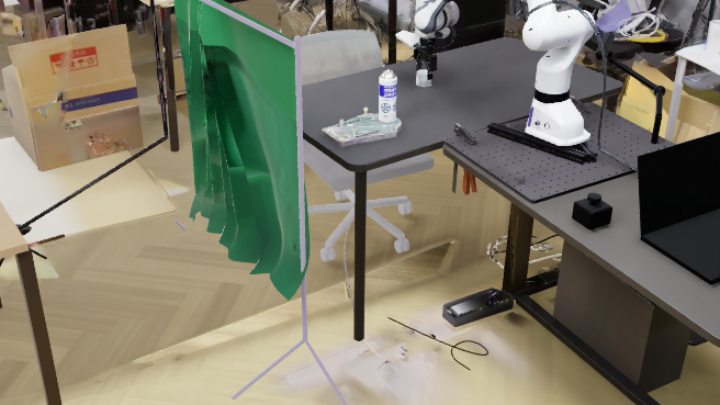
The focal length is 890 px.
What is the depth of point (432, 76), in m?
3.533
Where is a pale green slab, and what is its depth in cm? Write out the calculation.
Location: (348, 131)
Endpoints: (321, 133), (399, 119)
Size in the image = √((399 − 321)² + (133 − 119)²) = 79 px
True size ≈ 29.0 cm
Distance = focal length × true size ÷ size in the image = 890 × 29.0 ÷ 79 = 326.7 cm
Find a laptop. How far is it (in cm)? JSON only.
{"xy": [694, 199], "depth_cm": 251.1}
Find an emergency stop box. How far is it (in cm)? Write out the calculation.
Location: (592, 211)
Endpoints: (579, 199), (604, 224)
Size in the image = √((604 − 579)² + (224 − 199)²) = 35 px
True size ≈ 9.8 cm
Distance = focal length × true size ÷ size in the image = 890 × 9.8 ÷ 35 = 249.2 cm
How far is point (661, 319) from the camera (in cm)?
282.1
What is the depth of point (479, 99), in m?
3.329
